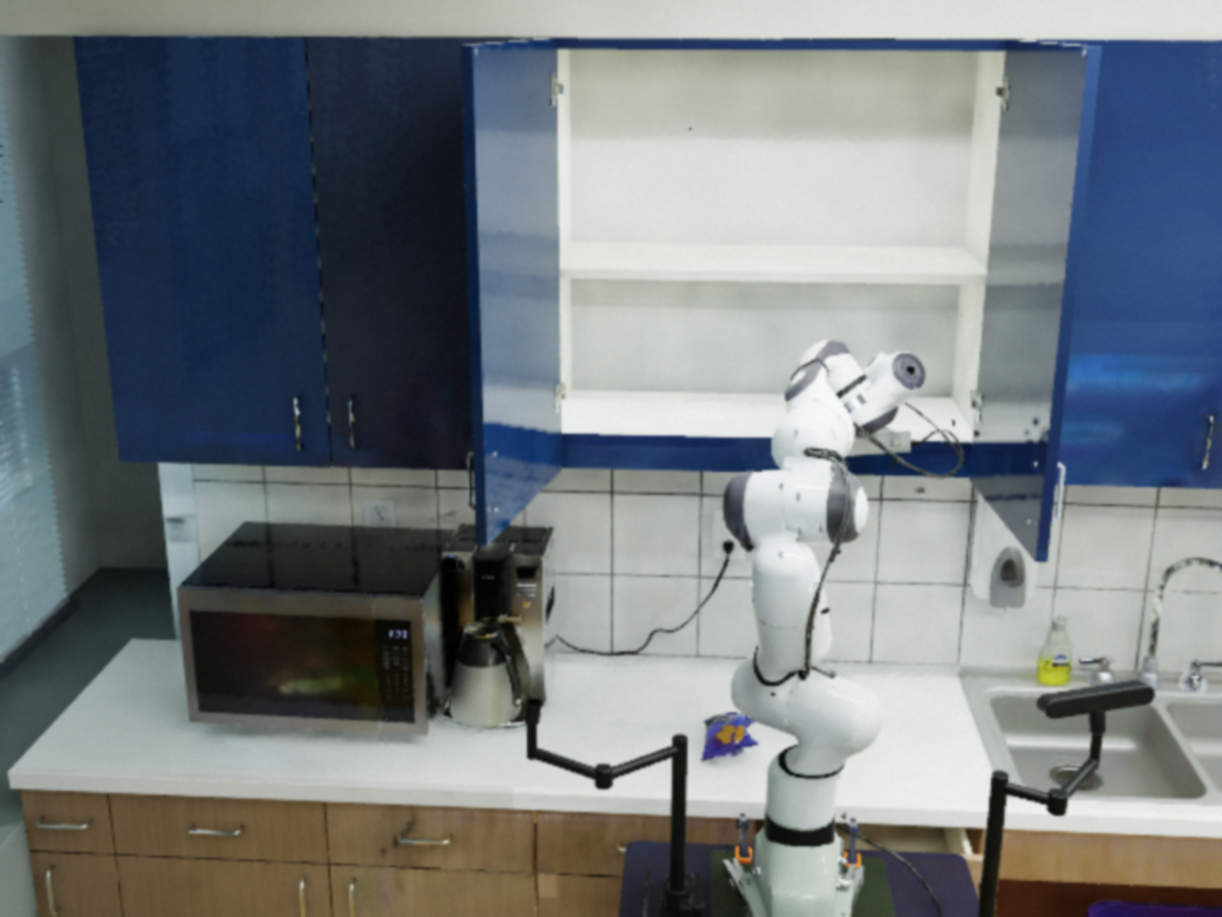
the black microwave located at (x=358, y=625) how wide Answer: 1.8 ft
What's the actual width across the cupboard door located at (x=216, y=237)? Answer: 1.4 ft
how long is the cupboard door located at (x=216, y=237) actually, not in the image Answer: 2.7 ft
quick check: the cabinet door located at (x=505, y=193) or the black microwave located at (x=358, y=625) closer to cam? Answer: the cabinet door
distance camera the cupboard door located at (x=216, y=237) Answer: 8.8 ft
